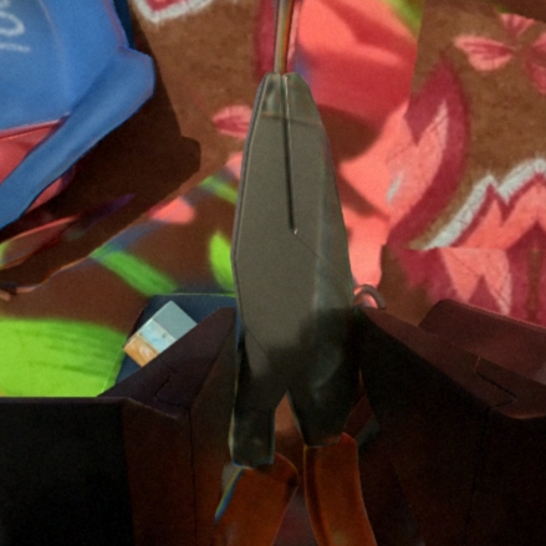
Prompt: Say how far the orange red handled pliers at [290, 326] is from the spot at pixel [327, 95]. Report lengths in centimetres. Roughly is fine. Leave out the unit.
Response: 17

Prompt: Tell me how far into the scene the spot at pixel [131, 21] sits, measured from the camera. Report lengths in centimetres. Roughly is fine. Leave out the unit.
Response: 21

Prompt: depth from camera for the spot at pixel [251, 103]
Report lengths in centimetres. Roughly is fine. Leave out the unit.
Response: 23

